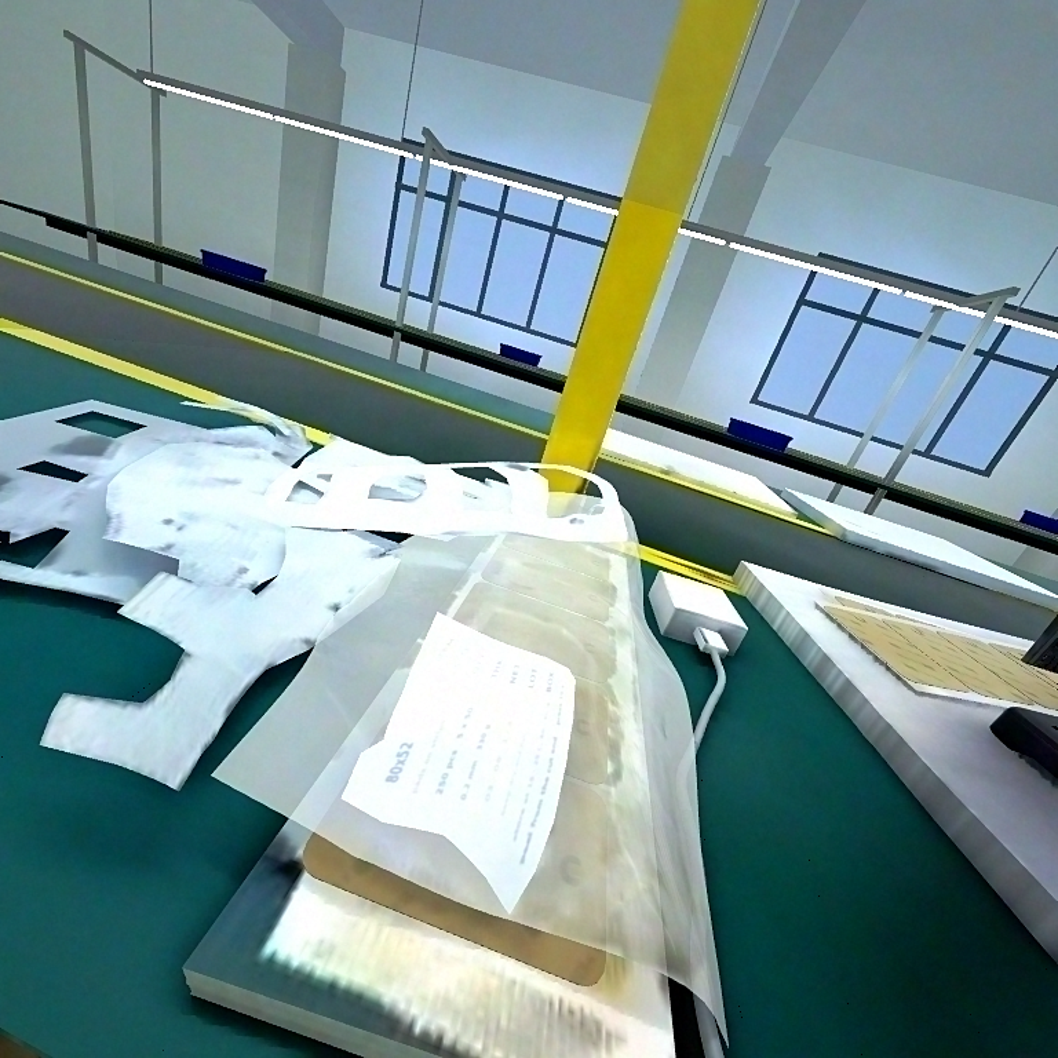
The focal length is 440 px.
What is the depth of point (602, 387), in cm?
35.4
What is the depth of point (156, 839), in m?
0.11
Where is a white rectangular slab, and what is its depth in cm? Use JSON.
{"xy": [926, 548], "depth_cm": 77.9}
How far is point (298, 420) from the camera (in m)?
0.48
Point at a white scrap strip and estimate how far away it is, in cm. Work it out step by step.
Pixel: (354, 504)
Edge pixels: (267, 488), (619, 505)
Apparent size = √((619 - 267)² + (505 - 488)²) = 352 px
True size ≈ 21.5 cm
Depth = focal length × true size / apparent size = 440 × 21.5 / 352 = 26.9 cm
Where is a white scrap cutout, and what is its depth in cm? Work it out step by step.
Pixel: (225, 666)
Edge pixels: (153, 578), (257, 677)
Apparent size = √((257 - 153)² + (677 - 578)²) = 144 px
True size ≈ 4.9 cm
Depth = focal length × true size / apparent size = 440 × 4.9 / 144 = 15.0 cm
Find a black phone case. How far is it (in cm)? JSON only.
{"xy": [1024, 740], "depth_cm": 23.3}
